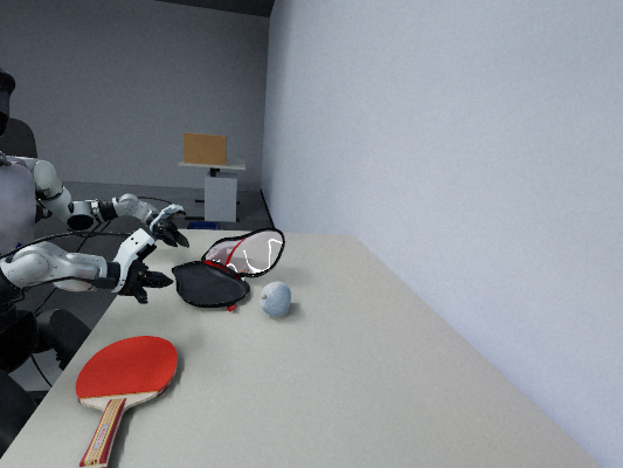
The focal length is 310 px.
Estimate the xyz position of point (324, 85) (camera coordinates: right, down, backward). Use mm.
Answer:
(73, -898, -1911)

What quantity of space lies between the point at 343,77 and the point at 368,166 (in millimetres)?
605

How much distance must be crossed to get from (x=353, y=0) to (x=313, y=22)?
2.582ft

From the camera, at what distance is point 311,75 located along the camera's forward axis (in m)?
2.205

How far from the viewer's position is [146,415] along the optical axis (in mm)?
449

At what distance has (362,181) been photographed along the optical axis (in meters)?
1.358

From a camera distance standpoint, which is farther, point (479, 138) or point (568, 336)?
point (479, 138)

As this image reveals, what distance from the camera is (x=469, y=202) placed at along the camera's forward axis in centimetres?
78.0

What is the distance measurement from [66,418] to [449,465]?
54.5 centimetres

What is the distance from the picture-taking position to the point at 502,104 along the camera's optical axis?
69.7 cm

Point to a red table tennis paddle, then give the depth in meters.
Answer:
(130, 378), 0.489 meters

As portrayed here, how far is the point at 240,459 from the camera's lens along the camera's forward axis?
0.410 meters

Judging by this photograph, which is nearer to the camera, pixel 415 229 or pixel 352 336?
pixel 352 336

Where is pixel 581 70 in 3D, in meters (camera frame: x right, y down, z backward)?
(0.445, -0.270, -0.550)

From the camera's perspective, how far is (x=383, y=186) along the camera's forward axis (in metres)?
1.181

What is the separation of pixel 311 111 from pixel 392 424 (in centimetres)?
204.6

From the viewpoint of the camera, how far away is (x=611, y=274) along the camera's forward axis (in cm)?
50.5

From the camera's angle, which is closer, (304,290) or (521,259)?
(521,259)

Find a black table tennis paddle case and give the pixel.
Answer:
(199,277)
